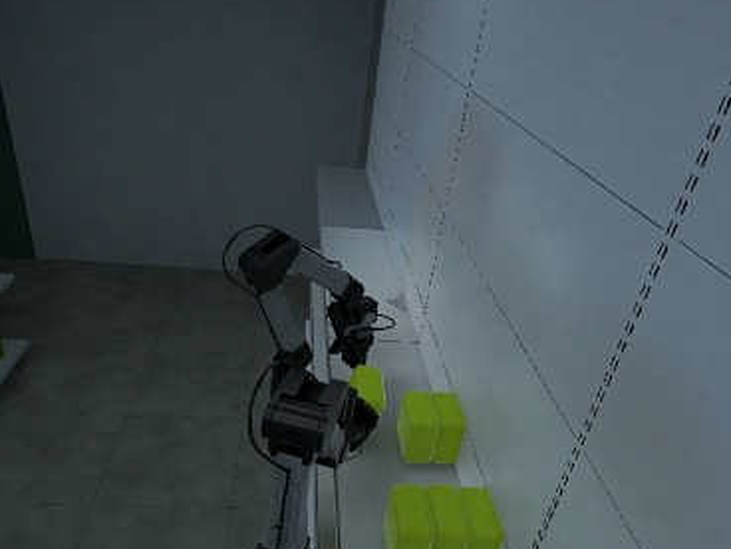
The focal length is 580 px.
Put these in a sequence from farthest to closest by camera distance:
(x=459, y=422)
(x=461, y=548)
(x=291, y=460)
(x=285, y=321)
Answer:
(x=285, y=321) > (x=459, y=422) > (x=461, y=548) > (x=291, y=460)

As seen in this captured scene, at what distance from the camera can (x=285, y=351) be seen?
1379mm

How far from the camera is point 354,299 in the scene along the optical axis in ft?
4.634

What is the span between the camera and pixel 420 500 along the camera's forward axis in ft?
3.396

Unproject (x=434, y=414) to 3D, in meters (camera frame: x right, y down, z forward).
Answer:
(0.153, 0.310, 1.270)

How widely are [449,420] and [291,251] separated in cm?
50.3

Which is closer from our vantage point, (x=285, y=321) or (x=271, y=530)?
(x=271, y=530)

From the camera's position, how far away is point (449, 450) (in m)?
1.281

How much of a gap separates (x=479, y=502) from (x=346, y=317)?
1.846 feet

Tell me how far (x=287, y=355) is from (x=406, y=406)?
12.23 inches

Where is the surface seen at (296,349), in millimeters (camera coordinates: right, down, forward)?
(-165, 179, 1388)

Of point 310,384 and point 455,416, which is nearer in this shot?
point 310,384

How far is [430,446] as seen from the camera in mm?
1269

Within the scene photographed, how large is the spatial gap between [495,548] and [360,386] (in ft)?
1.451

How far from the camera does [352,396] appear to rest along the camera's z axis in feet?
3.521

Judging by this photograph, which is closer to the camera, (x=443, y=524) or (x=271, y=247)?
(x=443, y=524)

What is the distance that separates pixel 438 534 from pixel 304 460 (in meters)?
0.352

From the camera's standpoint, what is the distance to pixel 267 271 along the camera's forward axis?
4.042 ft

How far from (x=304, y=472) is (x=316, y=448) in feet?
0.171

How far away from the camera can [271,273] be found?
1.240 metres

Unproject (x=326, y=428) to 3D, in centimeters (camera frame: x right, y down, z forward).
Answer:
(-5.2, 20.7, 76.8)

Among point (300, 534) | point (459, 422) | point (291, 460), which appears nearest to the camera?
point (291, 460)

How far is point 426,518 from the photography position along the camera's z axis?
0.998 metres
